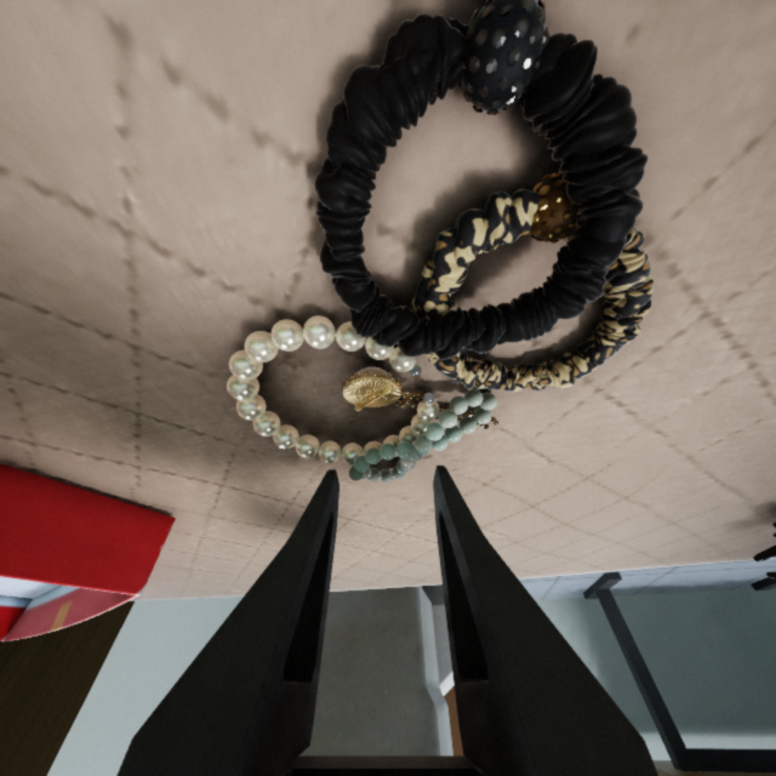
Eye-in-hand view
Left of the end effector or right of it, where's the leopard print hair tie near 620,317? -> right
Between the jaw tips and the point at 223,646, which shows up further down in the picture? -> the point at 223,646
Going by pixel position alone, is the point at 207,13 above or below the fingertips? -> above
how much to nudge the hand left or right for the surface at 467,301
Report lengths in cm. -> right by 2 centimetres
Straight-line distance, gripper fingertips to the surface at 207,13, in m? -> about 0.12 metres
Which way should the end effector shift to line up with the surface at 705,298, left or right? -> right
